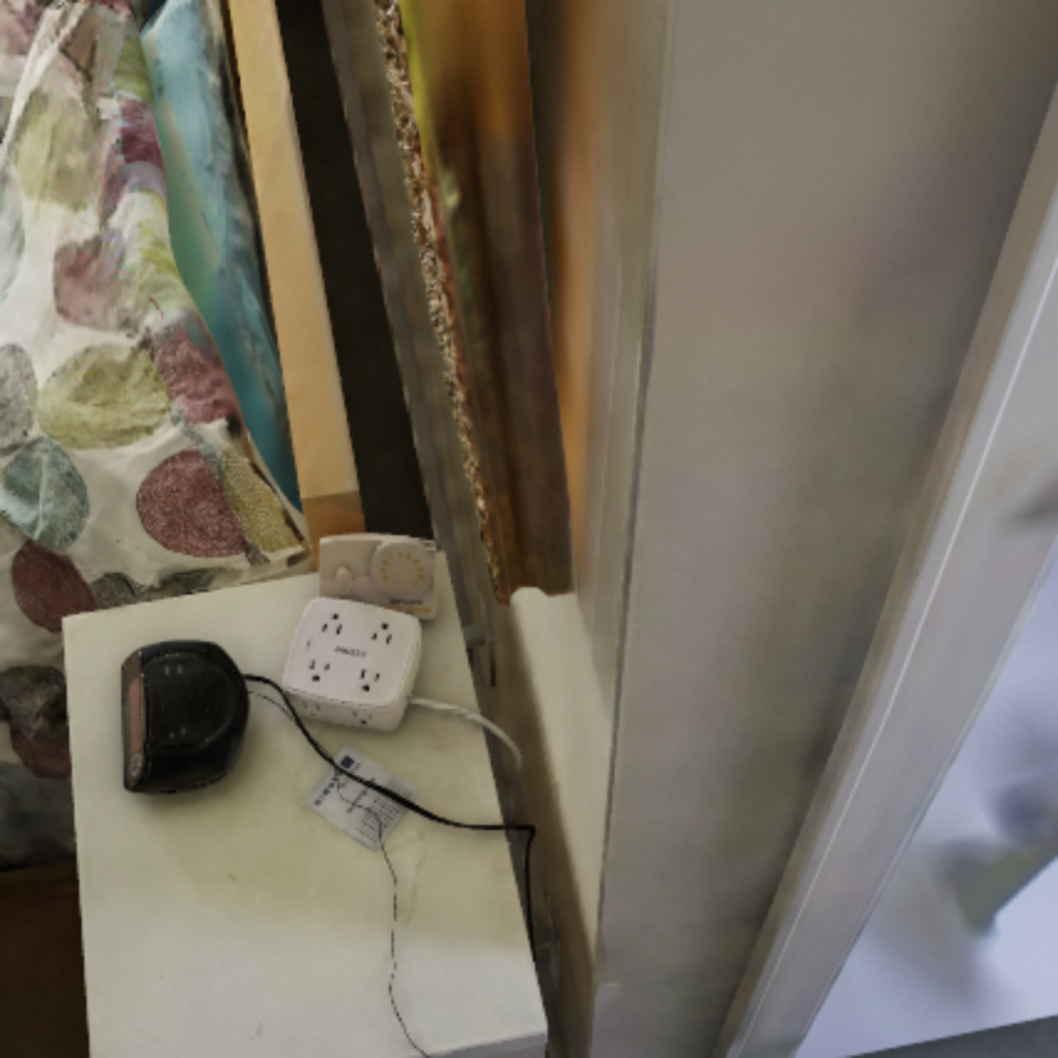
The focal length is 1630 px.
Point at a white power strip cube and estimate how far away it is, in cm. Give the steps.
Pixel: (343, 645)
Edge pixels: (290, 648), (413, 679)
Size in pixels = √((413 − 290)² + (679 − 648)²) = 127 px
Real size ≈ 11.1 cm
Distance = focal length × real size / size in pixels = 1630 × 11.1 / 127 = 142.5 cm
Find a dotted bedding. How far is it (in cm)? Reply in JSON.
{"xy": [65, 343], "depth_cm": 166.3}
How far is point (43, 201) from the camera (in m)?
1.77
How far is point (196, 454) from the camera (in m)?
1.60
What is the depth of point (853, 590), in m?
0.87
